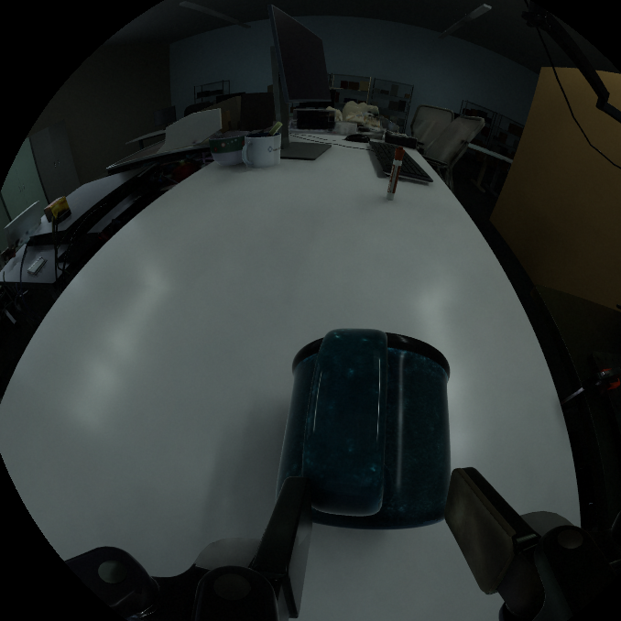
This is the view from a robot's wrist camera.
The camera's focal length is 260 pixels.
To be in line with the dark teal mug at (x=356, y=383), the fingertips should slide 0.8 cm left.
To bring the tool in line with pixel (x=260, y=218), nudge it left.
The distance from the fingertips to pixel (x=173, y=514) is 17.9 cm.
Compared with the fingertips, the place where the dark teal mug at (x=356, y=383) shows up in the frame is higher.
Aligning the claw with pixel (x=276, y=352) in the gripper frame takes 7.7 cm left and 3.5 cm up.
